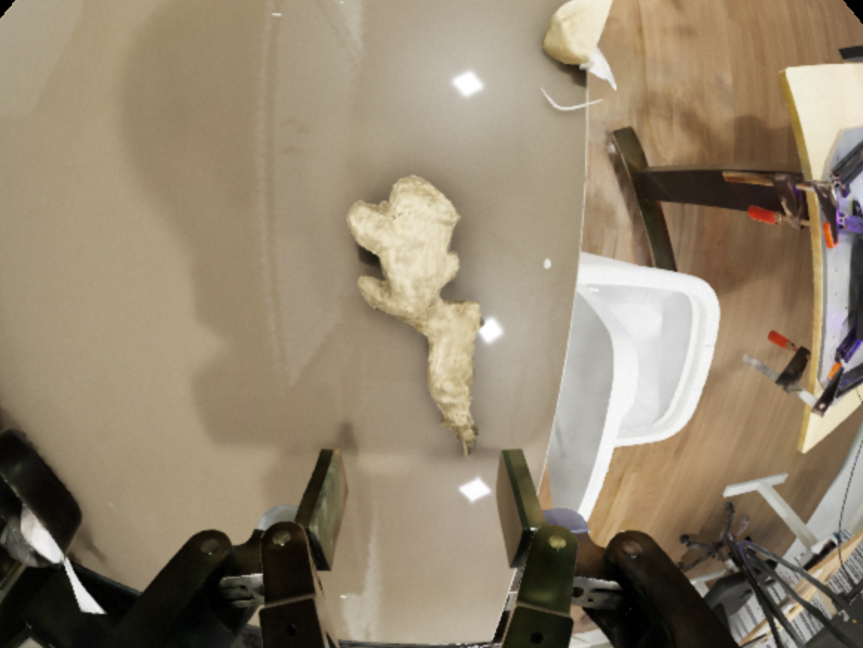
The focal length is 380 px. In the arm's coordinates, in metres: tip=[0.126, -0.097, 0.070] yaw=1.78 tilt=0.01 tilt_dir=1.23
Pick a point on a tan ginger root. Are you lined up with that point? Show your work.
Tan ginger root: at (413, 278)
Going straight down, the gripper lands at: (422, 396)
Offset right in the picture ≈ -0.003 m
Offset up in the picture ≈ 0.060 m
Picture right, in the arm's axes = (cos(yaw), sin(yaw)) = (cos(1.78), sin(1.78)) = (-0.208, 0.978)
Picture up, in the arm's axes = (-sin(yaw), cos(yaw)) = (-0.978, -0.208)
Move = offset right × picture right + offset up × picture up = -0.003 × (-0.208, 0.978) + 0.060 × (-0.978, -0.208) = (-0.058, -0.015) m
New position = tip + move = (0.126, -0.097) + (-0.058, -0.015) = (0.068, -0.112) m
Length of the move = √((-0.058)² + (-0.015)²) = 0.060 m
Lined up (within 0.02 m)? 0.060 ≥ 0.02, so no
